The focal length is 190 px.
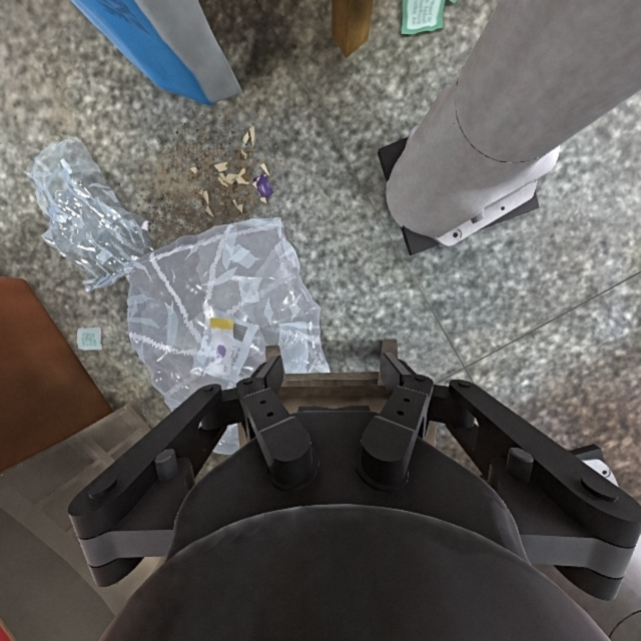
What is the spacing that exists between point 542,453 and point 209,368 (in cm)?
34.9

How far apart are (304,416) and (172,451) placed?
4.5cm

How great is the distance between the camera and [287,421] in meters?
0.062

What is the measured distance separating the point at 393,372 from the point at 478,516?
7.7cm

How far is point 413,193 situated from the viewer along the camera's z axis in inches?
9.96

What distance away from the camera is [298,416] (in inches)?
3.02

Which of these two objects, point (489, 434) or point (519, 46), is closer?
point (489, 434)

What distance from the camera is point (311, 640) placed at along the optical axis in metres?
0.014

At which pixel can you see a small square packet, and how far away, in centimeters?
(88, 341), 34.9 centimeters

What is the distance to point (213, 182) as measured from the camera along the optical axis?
31.7 cm

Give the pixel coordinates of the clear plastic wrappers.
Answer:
[60,174]

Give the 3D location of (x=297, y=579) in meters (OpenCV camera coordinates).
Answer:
(-0.002, 0.024, 0.017)

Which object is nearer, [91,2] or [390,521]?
[390,521]

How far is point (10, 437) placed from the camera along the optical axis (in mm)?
253

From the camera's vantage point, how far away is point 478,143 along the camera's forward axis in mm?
162

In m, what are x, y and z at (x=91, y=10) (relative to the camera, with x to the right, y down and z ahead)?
(-0.276, -0.374, 0.227)

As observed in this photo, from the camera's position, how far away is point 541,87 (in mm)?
117

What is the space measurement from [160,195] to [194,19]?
0.701 ft
